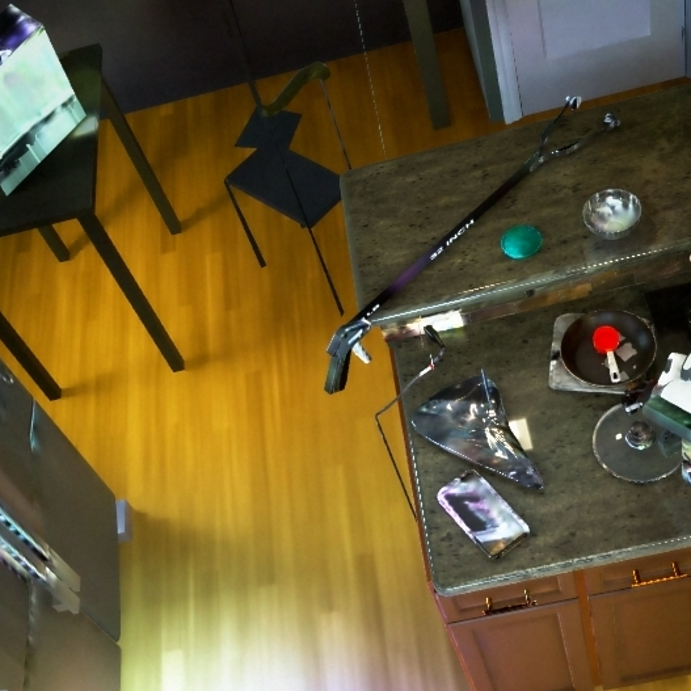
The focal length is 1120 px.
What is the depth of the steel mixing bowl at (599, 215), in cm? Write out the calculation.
True size ≈ 11.8 cm
Edge pixels: (587, 226), (638, 200)
Size in pixels = sqrt((638 - 587)^2 + (226 - 200)^2) = 57 px
Depth = focal length * true size / size in pixels = 1120 * 11.8 / 57 = 231.9 cm
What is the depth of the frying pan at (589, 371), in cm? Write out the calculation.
True size ≈ 20.0 cm
Edge pixels: (560, 344), (655, 352)
Size in pixels = sqrt((655 - 560)^2 + (352 - 344)^2) = 95 px
Depth = focal length * true size / size in pixels = 1120 * 20.0 / 95 = 235.8 cm
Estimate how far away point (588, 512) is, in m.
2.221
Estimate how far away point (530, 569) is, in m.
2.177
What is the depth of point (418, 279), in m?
2.453
